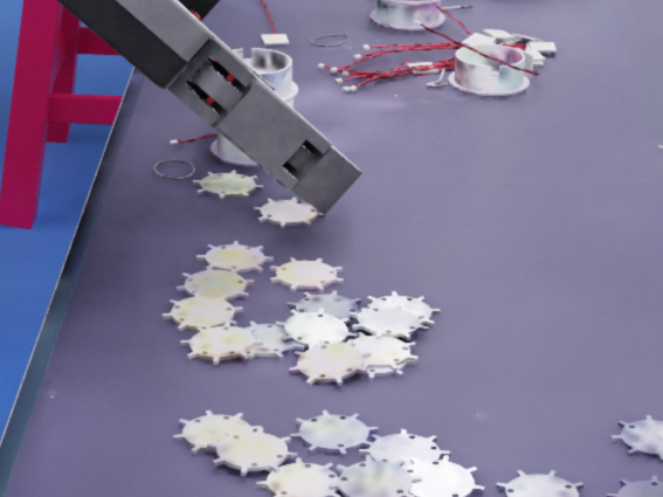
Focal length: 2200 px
### Is the point at (315, 385) less than 2.1 m away from where the picture was taken? Write 1 for yes and 0 for no.
1

### Work out how far the toothed plate @ (285, 213) is from the camera's viewpoint. (in m) Round it. Reply in plain English.
About 1.3 m.

### Work out how far the point at (621, 32) is from the camera's viewpoint. (in m) Round it. Reply in plain English.
1.7 m, roughly.

### Depth estimate for the point at (213, 115), please. (in m) Round it. Reply in plain English.
Roughly 1.2 m from the viewpoint.

### Which object, the point at (433, 221) or the point at (163, 475), has more distance to the camera? Reply in plain English.
The point at (433, 221) is the more distant one.

### From the viewpoint of this shot, is the point at (124, 112) under 0.7 m away? Write 1 for yes and 0 for no.
0

### Estimate, in the real 3D scene, the distance from the point at (433, 221) to the point at (213, 115). (in m) Round it. Reply in plain English.
About 0.2 m, straight-line.

### So how far is the toothed plate @ (285, 213) from the point at (163, 475) (m)? Round it. Reply in plain English.
Roughly 0.3 m in a straight line.

